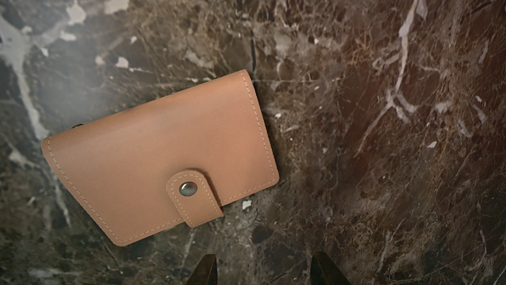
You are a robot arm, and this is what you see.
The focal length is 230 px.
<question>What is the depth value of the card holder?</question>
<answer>12.5cm</answer>
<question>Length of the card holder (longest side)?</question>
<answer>10.5cm</answer>
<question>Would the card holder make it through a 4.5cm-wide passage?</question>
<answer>no</answer>
